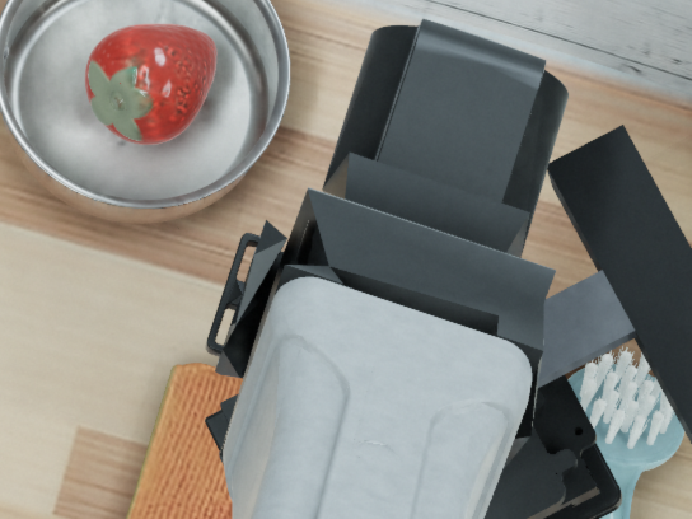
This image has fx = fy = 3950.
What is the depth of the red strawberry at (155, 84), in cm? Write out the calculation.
Physical size ≈ 4.1 cm
Edges: (85, 84), (210, 84)
Apparent size = 210 − 85 = 125 px
Depth = focal length × physical size / apparent size = 3950 × 4.1 / 125 = 129.6 cm
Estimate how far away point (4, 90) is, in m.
1.276
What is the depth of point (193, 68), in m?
1.278
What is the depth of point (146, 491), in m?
1.252
